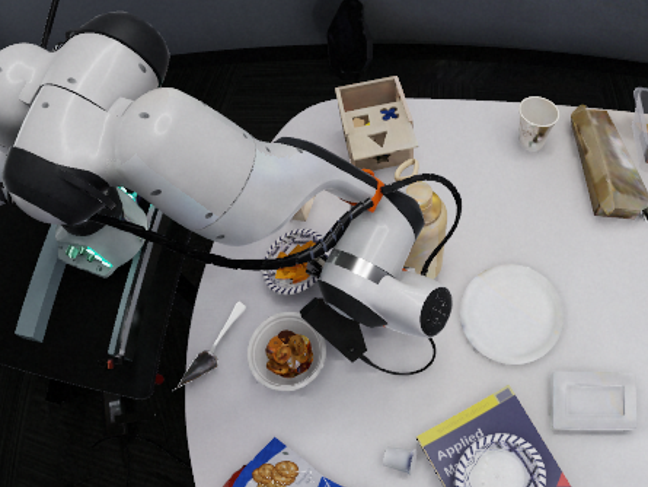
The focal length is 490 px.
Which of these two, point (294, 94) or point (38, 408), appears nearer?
point (38, 408)

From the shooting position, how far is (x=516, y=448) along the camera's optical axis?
0.698 meters

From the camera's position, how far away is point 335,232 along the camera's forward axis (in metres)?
0.548

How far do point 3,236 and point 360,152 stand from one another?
0.923m

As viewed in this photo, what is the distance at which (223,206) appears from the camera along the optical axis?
1.405 feet

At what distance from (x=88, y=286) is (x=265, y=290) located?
0.387 m

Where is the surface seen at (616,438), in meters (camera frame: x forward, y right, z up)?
(0.723, 0.517, -0.358)

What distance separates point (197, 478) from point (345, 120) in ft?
2.490

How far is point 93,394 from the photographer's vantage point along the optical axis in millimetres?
1777

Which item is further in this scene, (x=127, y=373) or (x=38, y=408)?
(x=38, y=408)

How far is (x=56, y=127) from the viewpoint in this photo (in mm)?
382

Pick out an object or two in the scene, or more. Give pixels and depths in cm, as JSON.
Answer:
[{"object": "blue snack bag", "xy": [278, 477], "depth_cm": 77.3}, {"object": "brown cardboard box", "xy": [607, 180], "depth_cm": 88.5}, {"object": "white plate", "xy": [523, 305], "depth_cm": 87.6}, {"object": "white tray", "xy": [609, 406], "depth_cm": 74.0}]

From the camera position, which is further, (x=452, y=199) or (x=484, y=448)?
(x=452, y=199)

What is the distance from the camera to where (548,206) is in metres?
0.965

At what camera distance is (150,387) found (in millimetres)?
838

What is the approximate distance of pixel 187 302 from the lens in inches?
48.25

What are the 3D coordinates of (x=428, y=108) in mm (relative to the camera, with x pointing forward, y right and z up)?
(1142, 250, 329)

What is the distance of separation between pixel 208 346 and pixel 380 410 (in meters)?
0.362
